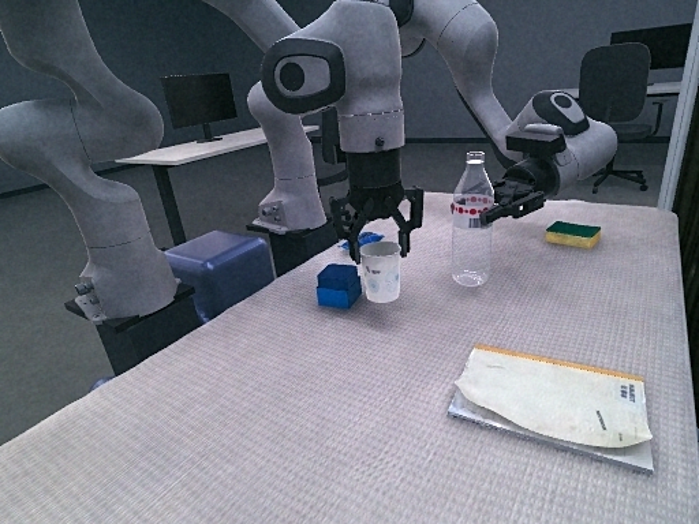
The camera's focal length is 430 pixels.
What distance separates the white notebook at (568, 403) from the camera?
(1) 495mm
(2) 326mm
1
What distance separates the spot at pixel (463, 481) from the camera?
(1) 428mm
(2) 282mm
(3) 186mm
1
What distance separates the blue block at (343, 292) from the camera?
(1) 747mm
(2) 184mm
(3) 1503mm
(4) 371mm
1
